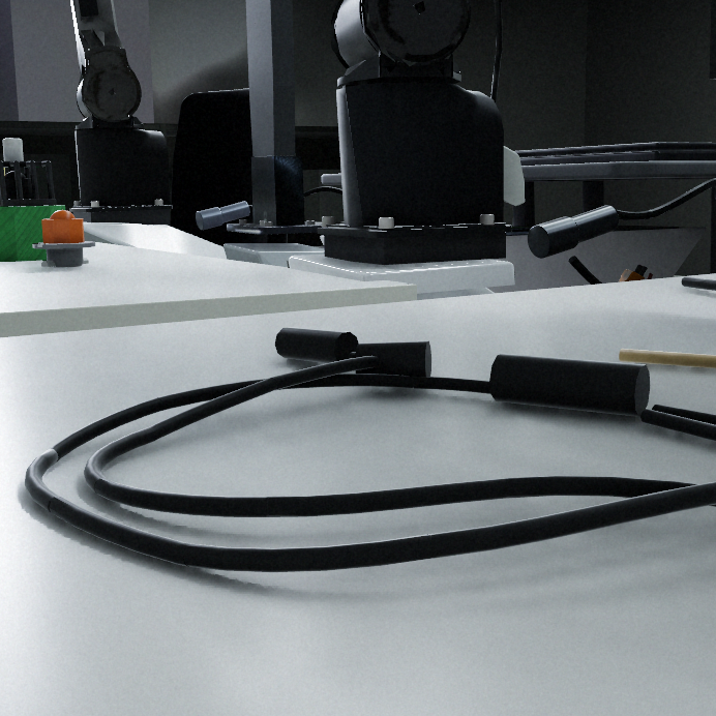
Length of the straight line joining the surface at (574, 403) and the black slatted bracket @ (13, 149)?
25.2 in
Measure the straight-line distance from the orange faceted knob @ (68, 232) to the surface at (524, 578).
23.6 in
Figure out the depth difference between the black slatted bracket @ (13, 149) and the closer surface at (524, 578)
25.1 in
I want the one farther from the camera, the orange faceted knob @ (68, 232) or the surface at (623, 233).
The surface at (623, 233)
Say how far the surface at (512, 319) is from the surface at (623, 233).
24.4 in
